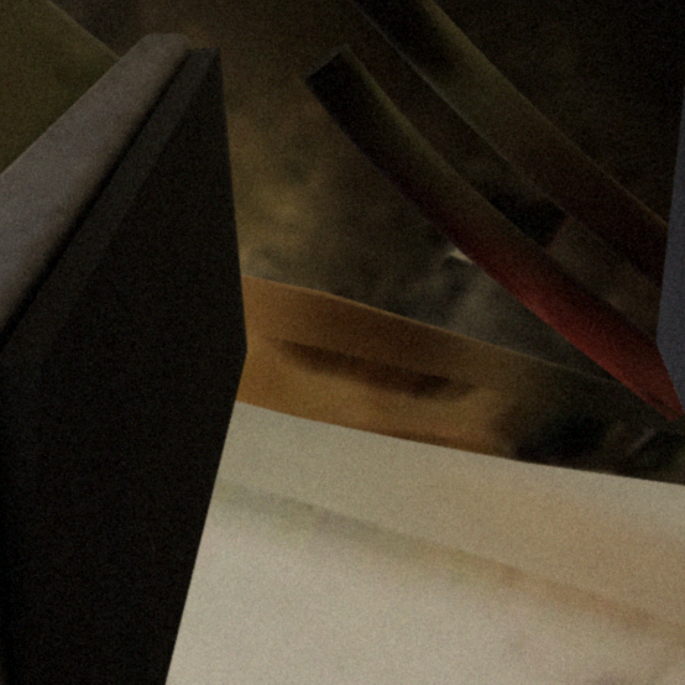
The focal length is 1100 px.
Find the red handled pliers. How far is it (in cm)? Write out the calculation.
Pixel: (501, 247)
Endpoints: (314, 62), (681, 415)
Span in the image = sqrt((681 - 314)**2 + (415 - 62)**2) = 509 px
True span ~ 11.2 cm
Depth = focal length * true span / span in the image = 1100 * 11.2 / 509 = 24.2 cm
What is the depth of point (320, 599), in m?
0.21
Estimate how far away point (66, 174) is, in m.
0.06
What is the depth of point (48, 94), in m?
0.20
